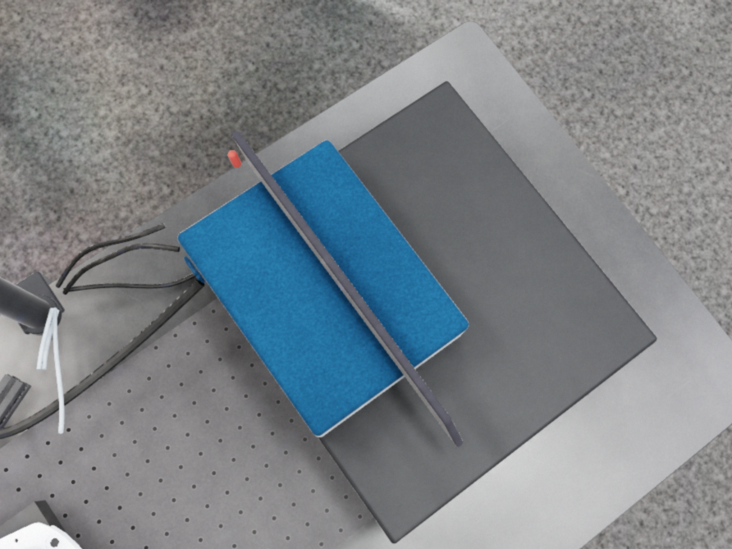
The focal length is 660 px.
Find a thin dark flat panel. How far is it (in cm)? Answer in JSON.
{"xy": [304, 229], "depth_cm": 59.8}
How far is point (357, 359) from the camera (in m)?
0.60
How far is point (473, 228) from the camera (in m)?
0.68
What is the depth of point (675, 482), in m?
1.49
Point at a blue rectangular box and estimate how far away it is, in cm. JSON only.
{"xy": [281, 319], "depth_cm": 60.4}
